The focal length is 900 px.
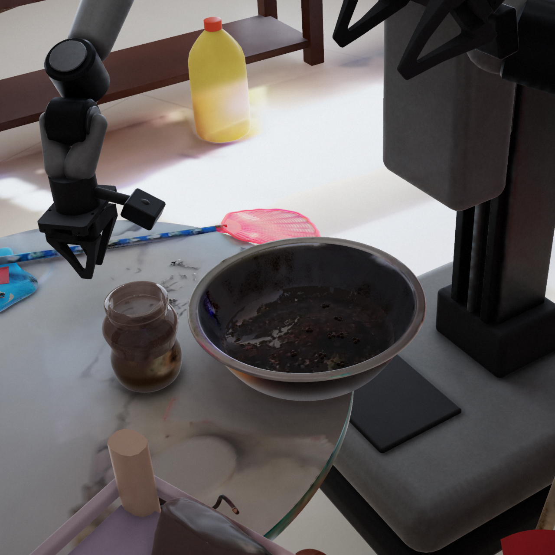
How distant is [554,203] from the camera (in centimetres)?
129.2

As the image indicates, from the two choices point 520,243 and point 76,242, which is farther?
point 520,243

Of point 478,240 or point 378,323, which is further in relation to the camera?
point 478,240

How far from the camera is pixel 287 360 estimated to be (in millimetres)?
1042

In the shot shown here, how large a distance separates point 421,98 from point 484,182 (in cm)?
13.3

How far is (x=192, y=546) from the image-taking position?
55.2 cm

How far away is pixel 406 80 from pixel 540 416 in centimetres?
53.7

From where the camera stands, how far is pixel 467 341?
1.423 m

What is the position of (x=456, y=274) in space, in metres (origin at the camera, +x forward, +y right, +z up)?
(1.385, 0.276, 0.004)

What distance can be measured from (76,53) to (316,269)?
1.290 feet

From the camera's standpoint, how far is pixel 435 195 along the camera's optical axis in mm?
1162

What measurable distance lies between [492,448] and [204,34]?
60.19 inches

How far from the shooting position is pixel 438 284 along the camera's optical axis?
1.598 m

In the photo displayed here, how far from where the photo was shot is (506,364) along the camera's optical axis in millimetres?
1372

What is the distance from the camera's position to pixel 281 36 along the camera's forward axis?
2968mm

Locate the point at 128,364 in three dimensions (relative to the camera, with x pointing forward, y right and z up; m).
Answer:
(1.001, -0.167, -0.097)

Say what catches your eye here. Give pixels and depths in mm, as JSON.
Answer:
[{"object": "yellow jug", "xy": [228, 82], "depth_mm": 2430}, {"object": "pink fly swatter", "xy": [289, 223], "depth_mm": 1352}]

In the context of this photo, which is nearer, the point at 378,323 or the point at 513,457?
the point at 378,323
